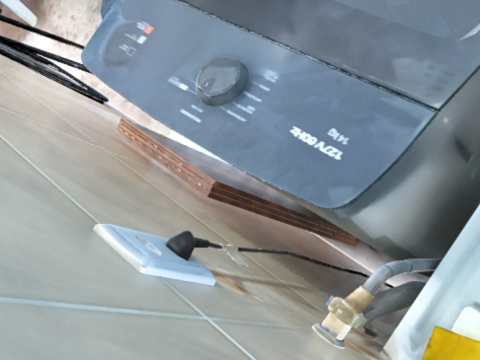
1. Measure the width of the grey dial located at column 224, row 85 from the image. (Unit: centimeters)
Roughly 7.5 cm.
2. What depth would a depth sensor at the camera report for the grey dial located at column 224, row 85? (Unit: centimeters)
It's roughly 82.0 cm from the lens.
3. Along the viewing direction, how far away is the water hose located at column 423, row 266? (Unit: centimeters)
The water hose located at column 423, row 266 sits about 72.5 cm away.
4. How far back from the lens is the power plug located at column 184, row 245? (Unit: centimeters)
It's roughly 61.7 cm from the lens.
